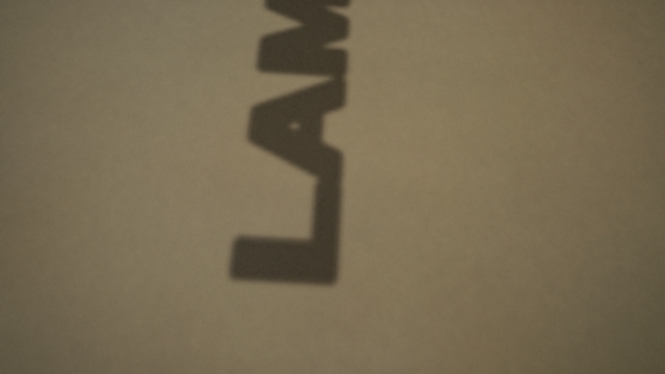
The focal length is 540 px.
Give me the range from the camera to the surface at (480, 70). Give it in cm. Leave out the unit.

7.5

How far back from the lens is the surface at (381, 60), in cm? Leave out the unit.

7.5

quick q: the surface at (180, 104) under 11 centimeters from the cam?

Yes.

